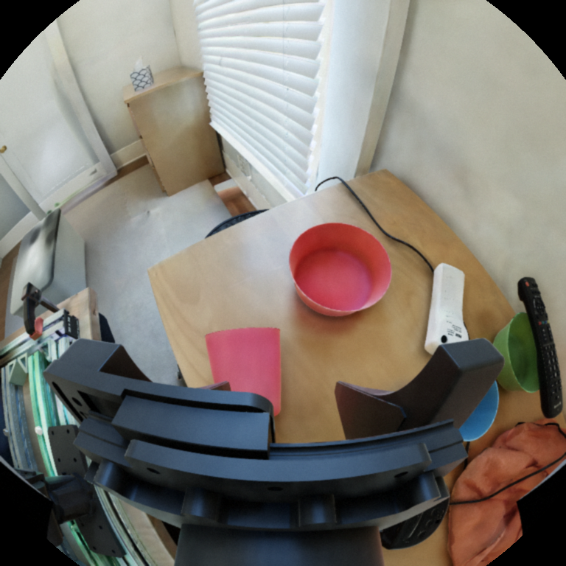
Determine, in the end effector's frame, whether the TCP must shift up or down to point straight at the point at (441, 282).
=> In the tool frame, pointing straight at the point at (441, 282) requires the gripper to move up.
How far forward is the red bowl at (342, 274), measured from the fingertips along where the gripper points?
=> 175 mm more.
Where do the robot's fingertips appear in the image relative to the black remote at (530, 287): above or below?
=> In the image, the robot's fingertips are below the black remote at (530, 287).
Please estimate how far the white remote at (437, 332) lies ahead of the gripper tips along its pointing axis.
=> I'd say 82 mm.
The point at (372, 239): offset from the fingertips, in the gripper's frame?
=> In the end effector's own frame, reaching the point at (372, 239) takes a move of 111 mm to the right, 58 mm up and 171 mm forward.
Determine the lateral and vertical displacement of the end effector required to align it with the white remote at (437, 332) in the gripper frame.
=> To center the white remote at (437, 332) on the tool axis, the gripper moves 179 mm to the right and 23 mm down.
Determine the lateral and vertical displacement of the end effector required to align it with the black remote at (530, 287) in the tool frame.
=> Move 368 mm to the right and 29 mm up.
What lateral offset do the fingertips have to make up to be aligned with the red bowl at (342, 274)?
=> Should be 77 mm to the right.
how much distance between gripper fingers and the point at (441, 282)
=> 255 mm, roughly.
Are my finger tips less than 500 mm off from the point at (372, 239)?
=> yep
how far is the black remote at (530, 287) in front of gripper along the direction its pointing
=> 91 mm or so.
